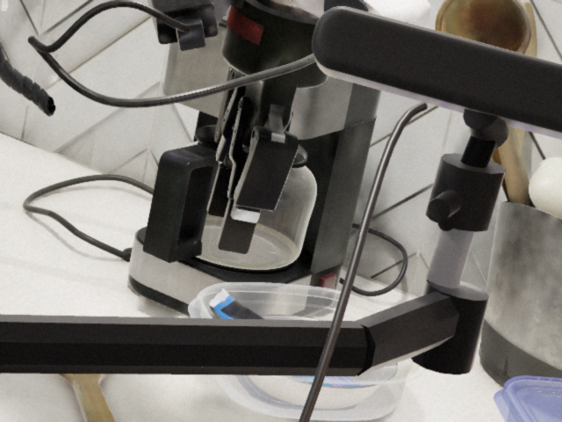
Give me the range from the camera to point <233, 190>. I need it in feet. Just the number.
4.5
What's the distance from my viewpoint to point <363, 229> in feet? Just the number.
2.8
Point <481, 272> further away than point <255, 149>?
yes
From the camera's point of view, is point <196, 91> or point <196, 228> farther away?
point <196, 228>
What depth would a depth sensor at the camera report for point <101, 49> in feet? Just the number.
6.5
